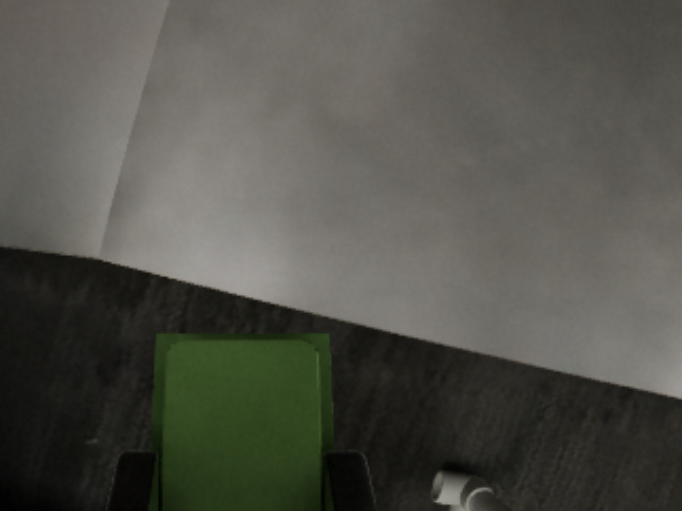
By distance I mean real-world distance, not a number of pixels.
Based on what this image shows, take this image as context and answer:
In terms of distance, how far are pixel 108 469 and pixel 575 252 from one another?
0.685 metres

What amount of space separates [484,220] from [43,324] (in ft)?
2.182

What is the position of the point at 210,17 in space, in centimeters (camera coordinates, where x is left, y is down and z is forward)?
(4.8, -9.0, 22.9)

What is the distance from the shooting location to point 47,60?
0.448ft

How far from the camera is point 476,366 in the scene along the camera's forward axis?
79.2cm

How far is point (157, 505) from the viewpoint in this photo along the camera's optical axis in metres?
0.099

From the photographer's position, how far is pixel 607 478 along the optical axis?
80.7 centimetres

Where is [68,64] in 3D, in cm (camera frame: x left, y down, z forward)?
(6.9, -5.0, 15.0)

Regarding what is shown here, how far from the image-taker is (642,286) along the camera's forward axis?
0.241 metres

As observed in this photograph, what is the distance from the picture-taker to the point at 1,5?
10.7 centimetres

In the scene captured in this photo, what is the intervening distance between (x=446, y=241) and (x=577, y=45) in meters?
0.099

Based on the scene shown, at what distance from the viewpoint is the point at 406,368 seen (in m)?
0.783

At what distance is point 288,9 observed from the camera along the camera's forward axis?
23.2 centimetres

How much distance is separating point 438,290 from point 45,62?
0.154 meters

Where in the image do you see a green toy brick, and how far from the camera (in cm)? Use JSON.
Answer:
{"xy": [239, 455], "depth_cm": 10.1}
